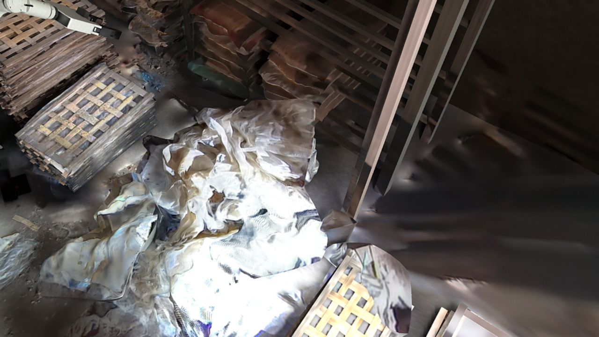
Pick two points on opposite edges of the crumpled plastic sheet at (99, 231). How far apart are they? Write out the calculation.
Real size ≈ 51.3 cm
Edge pixels: (81, 281), (121, 176)
Size in the image = √((121 − 81)² + (281 − 176)²) = 112 px
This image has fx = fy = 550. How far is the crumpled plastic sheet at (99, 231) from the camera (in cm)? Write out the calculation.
Depth = focal length × real size ÷ size in the image = 550 × 51.3 ÷ 112 = 251.9 cm
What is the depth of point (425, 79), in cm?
206.5
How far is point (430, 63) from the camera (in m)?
2.006
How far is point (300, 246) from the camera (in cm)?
232.7
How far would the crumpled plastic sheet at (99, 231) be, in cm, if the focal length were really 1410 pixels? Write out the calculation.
Depth = focal length × real size ÷ size in the image = 1410 × 51.3 ÷ 112 = 645.8 cm
